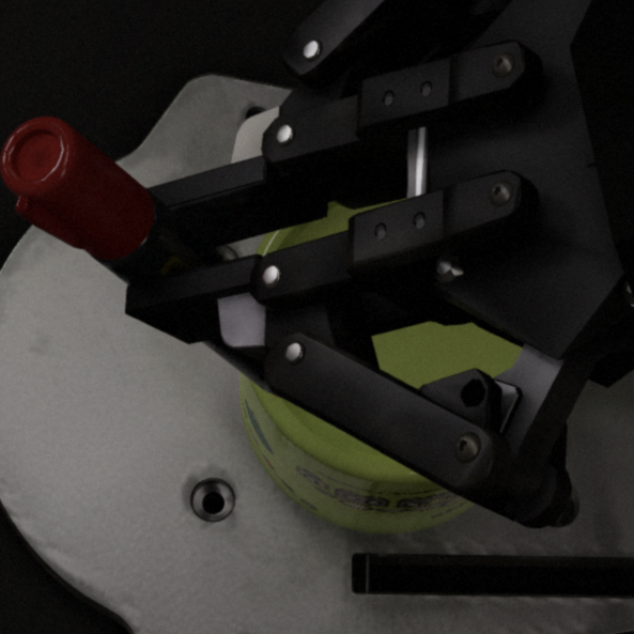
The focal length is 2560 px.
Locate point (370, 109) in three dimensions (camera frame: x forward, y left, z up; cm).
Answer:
(49.8, -1.0, 4.0)

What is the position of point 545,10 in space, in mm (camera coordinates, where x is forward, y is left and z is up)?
(492, -44, 59)

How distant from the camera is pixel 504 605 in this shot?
0.740 meters

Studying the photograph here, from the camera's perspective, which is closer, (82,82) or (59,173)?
(59,173)

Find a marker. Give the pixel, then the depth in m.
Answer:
(169, 230), 0.526 m

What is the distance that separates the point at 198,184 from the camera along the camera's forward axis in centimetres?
53.4

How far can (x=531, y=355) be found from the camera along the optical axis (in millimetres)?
474

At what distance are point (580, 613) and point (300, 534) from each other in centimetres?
8.4

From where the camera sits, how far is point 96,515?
744 millimetres

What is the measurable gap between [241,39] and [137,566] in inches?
6.69

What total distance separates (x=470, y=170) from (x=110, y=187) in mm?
71

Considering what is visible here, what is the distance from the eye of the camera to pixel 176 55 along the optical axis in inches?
31.28

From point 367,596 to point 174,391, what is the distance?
0.082m

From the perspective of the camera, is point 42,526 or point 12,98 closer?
point 42,526

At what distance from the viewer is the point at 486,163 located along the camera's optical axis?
0.488 meters

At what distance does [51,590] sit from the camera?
2.490 ft

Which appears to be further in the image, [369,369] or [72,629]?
[72,629]

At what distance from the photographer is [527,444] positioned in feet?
1.544
